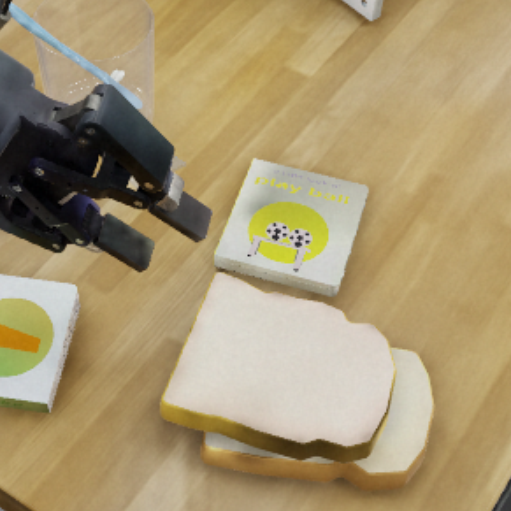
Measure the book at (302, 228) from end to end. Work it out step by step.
True size ≈ 9.0 cm
Edges: (231, 210), (352, 242)
Apparent size = sqrt((352 - 231)^2 + (242 - 210)^2) = 125 px
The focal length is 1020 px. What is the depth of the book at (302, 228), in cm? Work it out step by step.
Depth = focal length * true size / apparent size = 1020 * 9.0 / 125 = 73.4 cm
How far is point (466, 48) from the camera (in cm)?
87.3
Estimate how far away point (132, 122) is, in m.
0.53
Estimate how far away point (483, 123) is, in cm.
81.7
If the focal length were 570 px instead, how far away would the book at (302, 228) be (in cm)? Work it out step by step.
Depth = focal length * true size / apparent size = 570 * 9.0 / 125 = 41.0 cm
